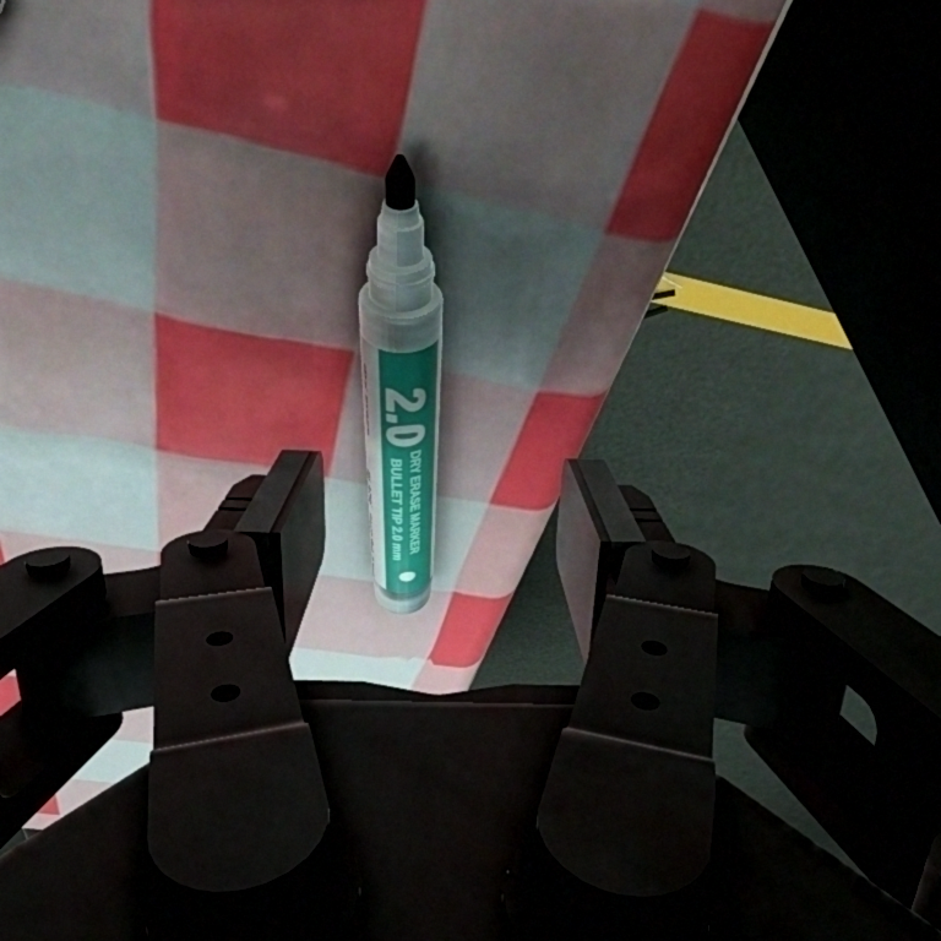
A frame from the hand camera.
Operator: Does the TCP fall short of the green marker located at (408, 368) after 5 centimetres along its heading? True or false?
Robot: False.
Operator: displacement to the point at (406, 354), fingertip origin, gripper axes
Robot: Left by 0.7 centimetres, up by 2.5 centimetres, forward by 2.0 centimetres.
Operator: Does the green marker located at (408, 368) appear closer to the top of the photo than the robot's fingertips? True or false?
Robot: True.
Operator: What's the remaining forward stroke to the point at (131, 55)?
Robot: 1.4 centimetres.
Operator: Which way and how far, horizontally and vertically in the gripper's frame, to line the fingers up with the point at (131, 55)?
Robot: Left by 5.0 centimetres, up by 7.6 centimetres.
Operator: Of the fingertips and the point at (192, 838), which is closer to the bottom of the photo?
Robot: The point at (192, 838).
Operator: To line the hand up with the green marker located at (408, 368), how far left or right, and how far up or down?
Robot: Left by 0.7 centimetres, up by 2.1 centimetres.
